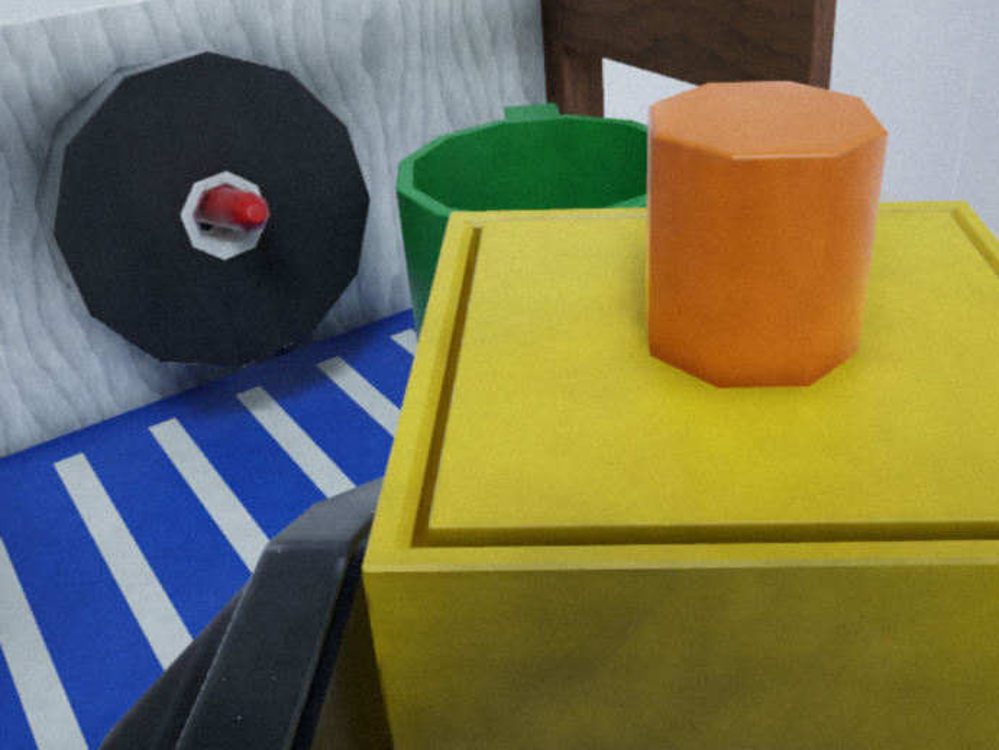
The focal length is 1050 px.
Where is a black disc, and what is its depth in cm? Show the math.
Pixel: (290, 274)
Opposite edges: (85, 104), (328, 312)
Span in pixels = sqrt((328 - 85)**2 + (312 - 104)**2) = 320 px
True span ~ 6.1 cm
Depth = focal length * true span / span in pixels = 1050 * 6.1 / 320 = 20.0 cm
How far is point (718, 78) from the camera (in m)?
0.22
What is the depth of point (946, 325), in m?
0.08
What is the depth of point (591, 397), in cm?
7.6
